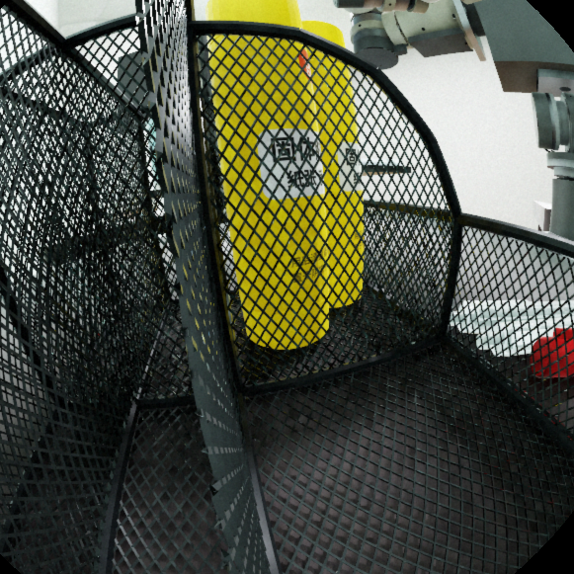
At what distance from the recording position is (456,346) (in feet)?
0.239

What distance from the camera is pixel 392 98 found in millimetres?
49

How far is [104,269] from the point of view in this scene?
0.057 metres

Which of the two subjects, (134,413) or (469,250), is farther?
(469,250)

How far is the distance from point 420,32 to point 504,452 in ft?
2.186

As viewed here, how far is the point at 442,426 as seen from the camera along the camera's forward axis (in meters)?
0.051

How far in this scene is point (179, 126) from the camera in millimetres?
23

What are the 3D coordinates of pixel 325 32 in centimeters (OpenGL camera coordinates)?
(1.6, 9.2, -6.3)

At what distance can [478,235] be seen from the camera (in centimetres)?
23.5

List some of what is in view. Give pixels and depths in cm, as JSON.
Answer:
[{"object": "black mesh pen holder", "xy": [226, 447], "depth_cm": 2.2}]

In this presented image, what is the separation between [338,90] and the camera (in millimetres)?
74

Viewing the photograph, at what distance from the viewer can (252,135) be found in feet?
0.188

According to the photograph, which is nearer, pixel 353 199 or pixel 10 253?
pixel 10 253

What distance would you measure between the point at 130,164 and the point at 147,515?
11.1 cm

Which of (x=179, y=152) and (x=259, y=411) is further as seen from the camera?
(x=259, y=411)

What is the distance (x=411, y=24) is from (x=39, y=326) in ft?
2.241

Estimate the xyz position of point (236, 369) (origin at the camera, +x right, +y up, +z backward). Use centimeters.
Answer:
(-1.2, -2.1, -6.2)

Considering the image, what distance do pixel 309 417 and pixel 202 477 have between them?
0.093 feet
